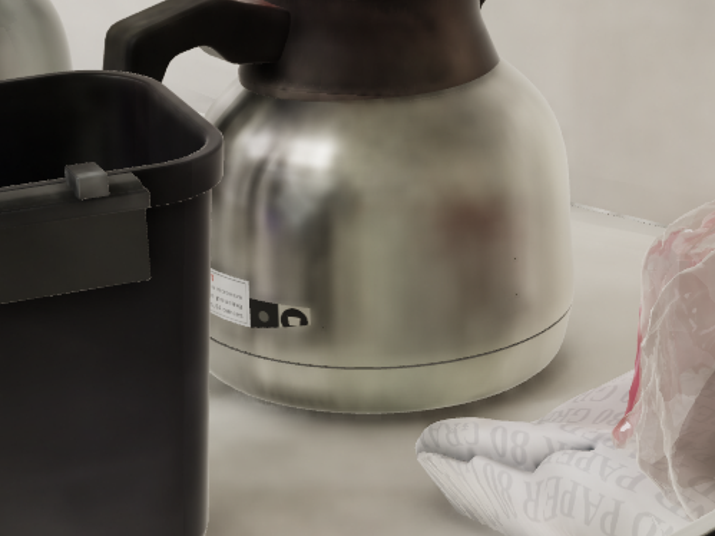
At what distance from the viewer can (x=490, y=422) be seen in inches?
53.08

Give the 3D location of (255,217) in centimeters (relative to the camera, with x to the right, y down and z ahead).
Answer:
(-4.1, -2.1, 145.3)

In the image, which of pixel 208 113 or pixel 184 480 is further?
pixel 208 113

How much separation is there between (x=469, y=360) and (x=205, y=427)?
174mm

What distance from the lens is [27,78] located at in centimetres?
136.4

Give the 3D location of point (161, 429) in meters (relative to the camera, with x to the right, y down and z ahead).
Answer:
(-0.071, 0.058, 1.300)

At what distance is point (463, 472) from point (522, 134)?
0.578 feet

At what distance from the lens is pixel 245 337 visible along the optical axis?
1.470 meters

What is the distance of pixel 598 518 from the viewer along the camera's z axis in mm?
1295

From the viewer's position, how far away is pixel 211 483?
141.1 centimetres

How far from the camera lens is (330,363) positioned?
1.454 m

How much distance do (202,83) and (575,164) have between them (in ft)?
0.797

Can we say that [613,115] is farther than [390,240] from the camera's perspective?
Yes

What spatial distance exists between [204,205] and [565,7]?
17.17 inches

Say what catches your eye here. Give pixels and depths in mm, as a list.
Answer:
- steel coffee pot [340, 194]: 1435 mm

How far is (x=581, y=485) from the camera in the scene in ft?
4.267

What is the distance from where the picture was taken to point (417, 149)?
1.437m

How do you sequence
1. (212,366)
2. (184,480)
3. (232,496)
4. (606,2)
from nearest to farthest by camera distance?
(184,480) < (232,496) < (212,366) < (606,2)
